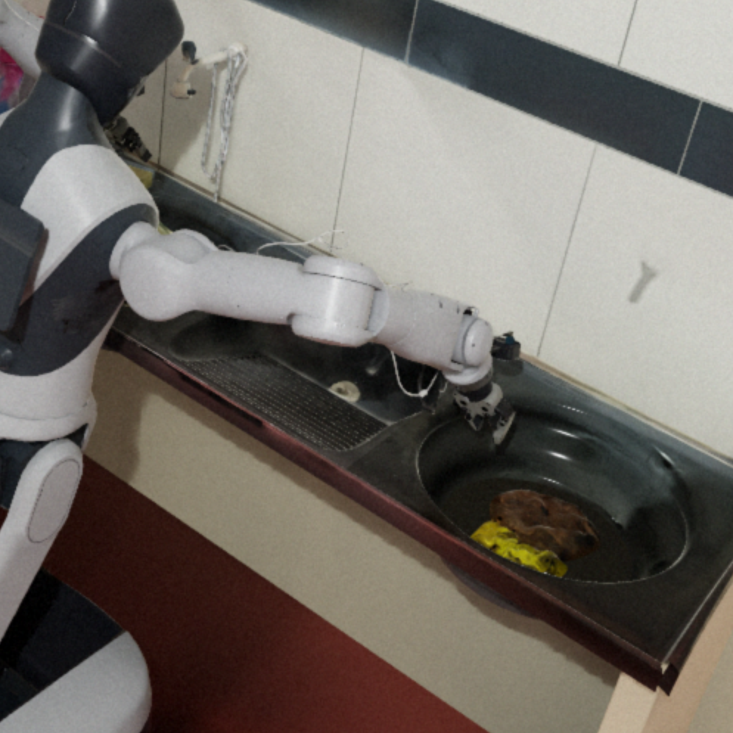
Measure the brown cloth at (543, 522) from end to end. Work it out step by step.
Actual span ~ 19.8 cm
Endpoints: (491, 502), (600, 545)
Span in the image = sqrt((600 - 491)**2 + (545 - 502)**2) = 117 px
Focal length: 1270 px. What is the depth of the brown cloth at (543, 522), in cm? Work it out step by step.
Distance from the camera = focal length * actual span / span in the image = 1270 * 19.8 / 117 = 214.9 cm
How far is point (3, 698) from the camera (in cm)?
233.7
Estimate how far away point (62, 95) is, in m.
1.84
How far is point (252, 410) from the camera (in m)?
2.14
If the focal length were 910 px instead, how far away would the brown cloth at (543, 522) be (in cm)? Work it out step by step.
Distance from the camera = focal length * actual span / span in the image = 910 * 19.8 / 117 = 154.0 cm
